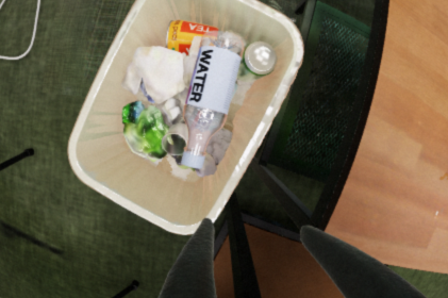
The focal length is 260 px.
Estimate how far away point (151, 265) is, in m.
0.76
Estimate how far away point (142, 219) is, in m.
0.74
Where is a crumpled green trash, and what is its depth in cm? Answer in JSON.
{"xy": [152, 130], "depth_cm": 41.4}
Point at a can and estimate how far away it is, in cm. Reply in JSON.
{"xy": [253, 63], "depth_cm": 36.1}
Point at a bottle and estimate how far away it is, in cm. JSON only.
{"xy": [202, 114], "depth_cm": 34.9}
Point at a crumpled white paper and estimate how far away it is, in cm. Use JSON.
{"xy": [148, 64], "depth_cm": 35.6}
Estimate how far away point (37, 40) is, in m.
0.70
